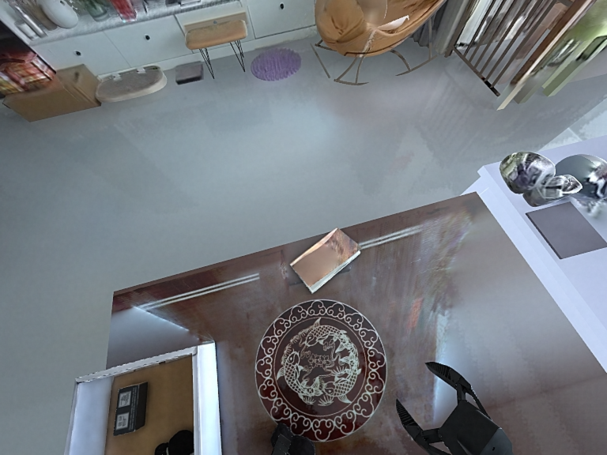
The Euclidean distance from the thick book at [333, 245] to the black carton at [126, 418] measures 753 mm.
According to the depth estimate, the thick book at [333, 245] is 733 mm from the camera.
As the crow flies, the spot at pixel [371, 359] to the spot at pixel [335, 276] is 258 mm.
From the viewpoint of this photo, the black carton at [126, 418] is 577 mm away.
